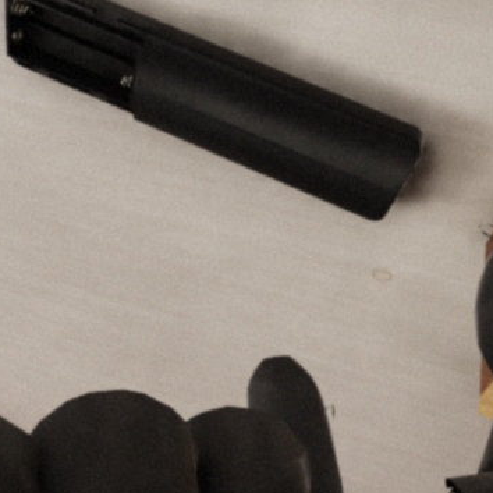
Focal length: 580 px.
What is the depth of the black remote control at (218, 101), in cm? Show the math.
Real size ≈ 15.0 cm
Edges: (5, 13), (407, 179)
Size in pixels = √((407 − 5)² + (179 − 13)²) = 435 px
Depth = focal length × real size / size in pixels = 580 × 15.0 / 435 = 20.0 cm
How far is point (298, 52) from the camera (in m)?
0.19
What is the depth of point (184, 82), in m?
0.19
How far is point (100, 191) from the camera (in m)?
0.26
